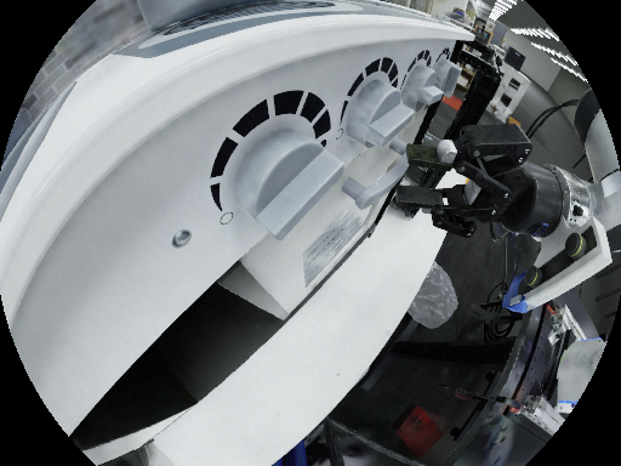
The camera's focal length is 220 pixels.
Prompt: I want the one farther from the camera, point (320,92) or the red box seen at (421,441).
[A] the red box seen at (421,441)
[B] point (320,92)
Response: A

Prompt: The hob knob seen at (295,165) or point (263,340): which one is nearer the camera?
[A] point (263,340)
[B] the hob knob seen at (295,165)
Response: B

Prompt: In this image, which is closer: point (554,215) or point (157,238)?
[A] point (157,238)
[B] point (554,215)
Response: A

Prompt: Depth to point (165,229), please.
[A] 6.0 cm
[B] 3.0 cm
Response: A

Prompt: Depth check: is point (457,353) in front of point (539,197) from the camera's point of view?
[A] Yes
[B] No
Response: B

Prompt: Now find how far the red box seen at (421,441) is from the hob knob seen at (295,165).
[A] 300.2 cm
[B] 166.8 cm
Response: B

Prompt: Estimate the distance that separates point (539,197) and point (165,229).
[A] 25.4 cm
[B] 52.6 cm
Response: A

